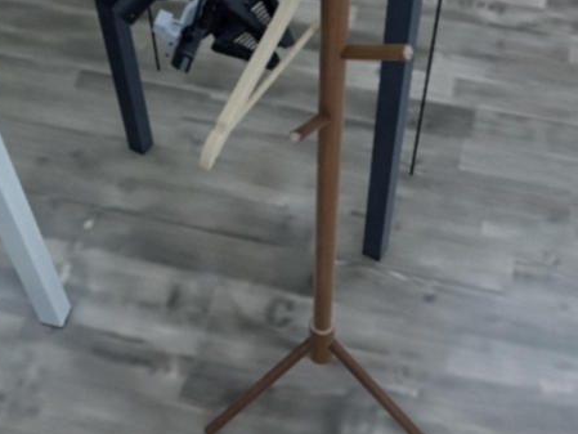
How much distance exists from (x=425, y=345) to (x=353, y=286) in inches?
7.73

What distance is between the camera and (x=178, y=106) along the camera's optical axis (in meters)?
2.240

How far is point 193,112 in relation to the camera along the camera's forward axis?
222.8cm

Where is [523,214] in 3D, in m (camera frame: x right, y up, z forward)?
(0.524, 0.006, 2.047)

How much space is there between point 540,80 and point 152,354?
3.855 ft

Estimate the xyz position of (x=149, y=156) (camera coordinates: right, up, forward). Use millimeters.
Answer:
(-331, 144, 2151)

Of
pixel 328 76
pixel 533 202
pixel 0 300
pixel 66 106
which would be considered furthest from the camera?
pixel 66 106

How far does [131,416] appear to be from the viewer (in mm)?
1788

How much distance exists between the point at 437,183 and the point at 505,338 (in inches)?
15.90

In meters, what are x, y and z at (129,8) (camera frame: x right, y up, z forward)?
(-0.183, 0.239, 1.028)

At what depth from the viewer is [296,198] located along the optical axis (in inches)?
81.77

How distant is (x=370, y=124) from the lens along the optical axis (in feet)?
7.219

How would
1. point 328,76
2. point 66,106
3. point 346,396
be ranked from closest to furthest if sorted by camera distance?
point 328,76 < point 346,396 < point 66,106

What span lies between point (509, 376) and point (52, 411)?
902 mm

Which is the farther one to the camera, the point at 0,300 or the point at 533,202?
the point at 533,202

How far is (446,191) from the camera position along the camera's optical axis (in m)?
2.085

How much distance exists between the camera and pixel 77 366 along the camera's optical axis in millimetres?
1848

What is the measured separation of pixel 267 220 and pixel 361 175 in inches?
9.85

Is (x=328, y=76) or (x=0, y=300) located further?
(x=0, y=300)

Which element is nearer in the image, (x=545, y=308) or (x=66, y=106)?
(x=545, y=308)

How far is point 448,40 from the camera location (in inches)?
92.86

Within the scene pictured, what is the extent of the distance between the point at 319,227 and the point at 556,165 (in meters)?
0.982

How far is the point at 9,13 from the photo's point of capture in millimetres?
2438
